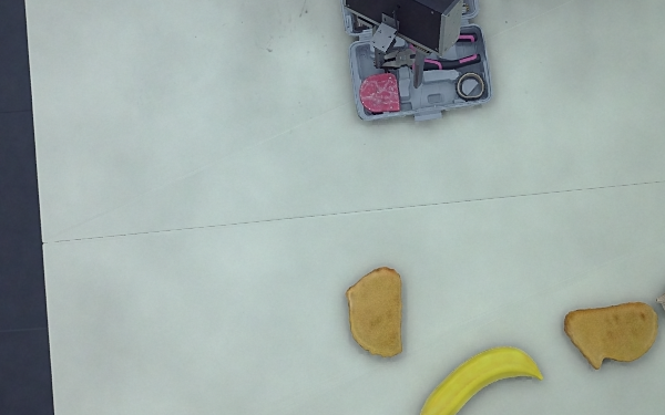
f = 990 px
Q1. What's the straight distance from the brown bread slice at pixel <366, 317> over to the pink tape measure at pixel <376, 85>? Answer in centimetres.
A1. 34

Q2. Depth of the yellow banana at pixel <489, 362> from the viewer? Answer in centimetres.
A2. 139

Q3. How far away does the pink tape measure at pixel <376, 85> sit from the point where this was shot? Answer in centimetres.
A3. 145

